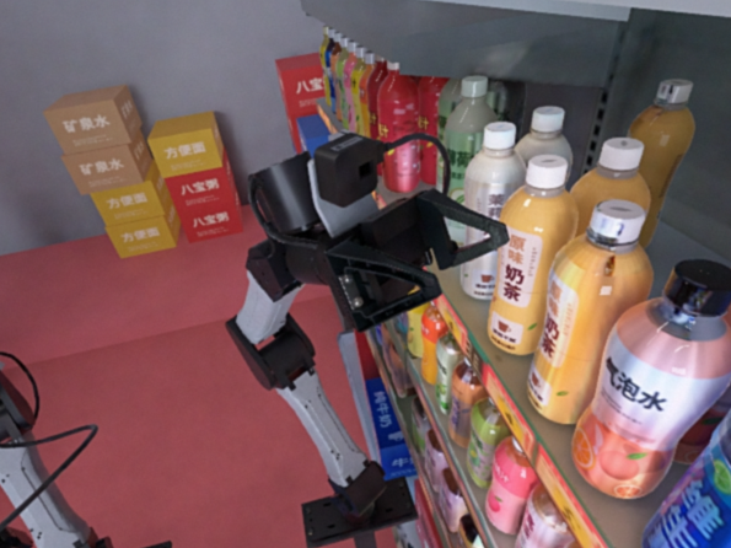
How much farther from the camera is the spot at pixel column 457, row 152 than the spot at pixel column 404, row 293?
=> roughly 9 inches
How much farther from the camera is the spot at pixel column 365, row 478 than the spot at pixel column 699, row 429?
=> roughly 14 inches
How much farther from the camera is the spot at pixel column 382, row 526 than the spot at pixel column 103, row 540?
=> roughly 4 inches
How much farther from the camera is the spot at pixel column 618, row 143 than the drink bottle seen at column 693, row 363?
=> roughly 5 inches
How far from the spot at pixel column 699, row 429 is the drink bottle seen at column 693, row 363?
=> roughly 5 inches
